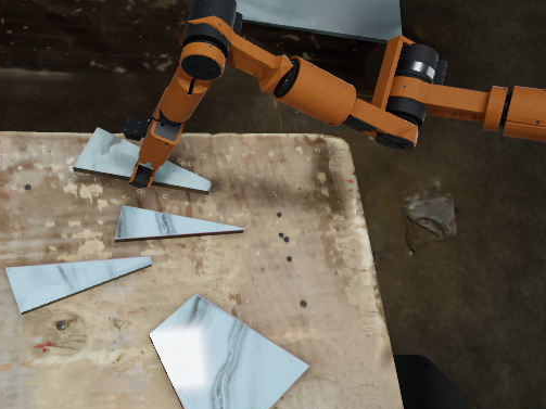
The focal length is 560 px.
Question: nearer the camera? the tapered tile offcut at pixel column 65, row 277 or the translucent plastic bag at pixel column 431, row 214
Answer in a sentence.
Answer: In this photo, of the tapered tile offcut at pixel column 65, row 277 and the translucent plastic bag at pixel column 431, row 214, the one closer to the camera is the tapered tile offcut.

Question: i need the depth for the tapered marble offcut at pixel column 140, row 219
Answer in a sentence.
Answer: The distance between the lens and the tapered marble offcut at pixel column 140, row 219 is 92.6 cm.

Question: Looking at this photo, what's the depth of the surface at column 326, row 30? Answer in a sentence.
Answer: Along the camera's viewing axis, the surface at column 326, row 30 is 233.5 cm out.

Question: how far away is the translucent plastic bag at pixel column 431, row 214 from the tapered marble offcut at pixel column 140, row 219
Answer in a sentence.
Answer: Between the tapered marble offcut at pixel column 140, row 219 and the translucent plastic bag at pixel column 431, row 214, the distance is 145.1 cm.

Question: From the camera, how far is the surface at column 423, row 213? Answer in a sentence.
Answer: By my estimate, the surface at column 423, row 213 is 212.4 cm from the camera.

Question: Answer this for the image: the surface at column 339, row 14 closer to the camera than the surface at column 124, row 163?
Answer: No.

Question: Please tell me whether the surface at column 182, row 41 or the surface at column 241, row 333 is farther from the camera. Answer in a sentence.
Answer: Between the surface at column 182, row 41 and the surface at column 241, row 333, the one lying at greater depth is the surface at column 241, row 333.

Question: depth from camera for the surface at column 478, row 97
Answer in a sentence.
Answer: Seen from the camera, the surface at column 478, row 97 lies at a depth of 76.8 cm.

